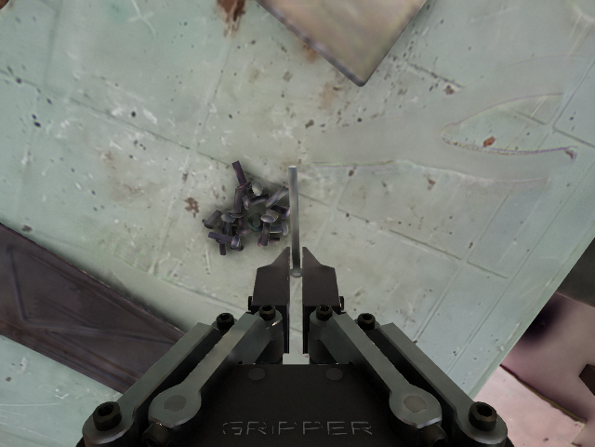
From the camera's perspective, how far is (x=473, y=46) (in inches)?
9.16

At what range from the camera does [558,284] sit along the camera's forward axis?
0.929 feet

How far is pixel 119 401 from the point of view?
91mm

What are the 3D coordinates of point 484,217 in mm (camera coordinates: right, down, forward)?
(121, -4, 269)

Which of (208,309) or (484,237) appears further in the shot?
(208,309)

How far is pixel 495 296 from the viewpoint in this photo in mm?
288

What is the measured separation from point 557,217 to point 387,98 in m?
0.135

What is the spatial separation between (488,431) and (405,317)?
0.714 feet

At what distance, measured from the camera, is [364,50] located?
18.2 cm

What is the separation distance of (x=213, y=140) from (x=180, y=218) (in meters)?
0.058

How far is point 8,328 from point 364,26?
319 mm

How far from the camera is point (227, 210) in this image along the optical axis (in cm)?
27.3

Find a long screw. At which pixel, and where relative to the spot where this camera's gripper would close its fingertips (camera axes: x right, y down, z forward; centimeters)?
[293,200], offset (-0.1, -2.2, -2.7)

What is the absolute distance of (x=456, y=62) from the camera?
0.775 feet

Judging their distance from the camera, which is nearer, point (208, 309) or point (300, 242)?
point (300, 242)

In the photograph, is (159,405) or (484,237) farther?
(484,237)

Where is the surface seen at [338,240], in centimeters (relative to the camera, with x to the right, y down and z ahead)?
(2.8, 1.1, 27.8)

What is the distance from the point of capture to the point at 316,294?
0.475ft
